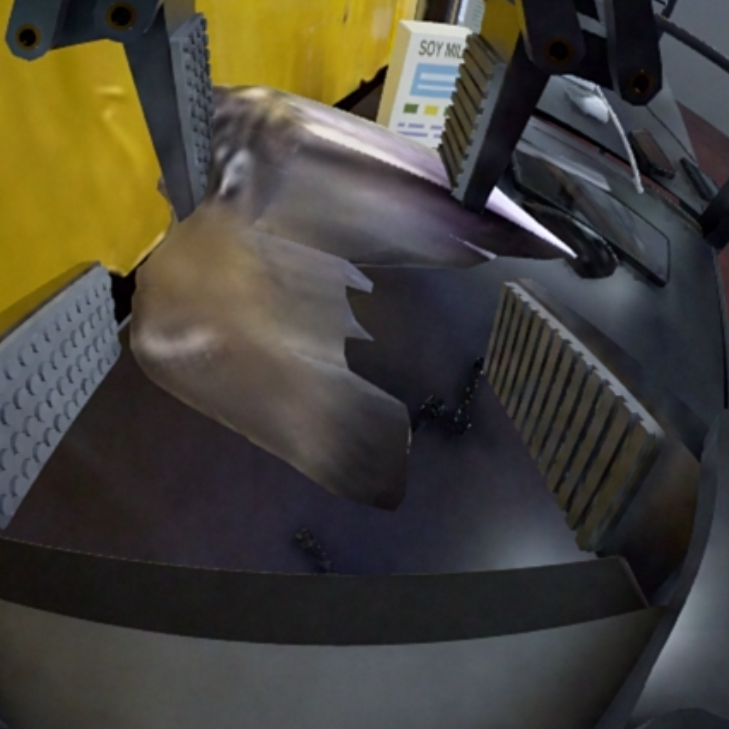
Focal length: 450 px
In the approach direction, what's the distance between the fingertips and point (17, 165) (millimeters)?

around 100 mm

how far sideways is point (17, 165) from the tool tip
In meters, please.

0.141 m left

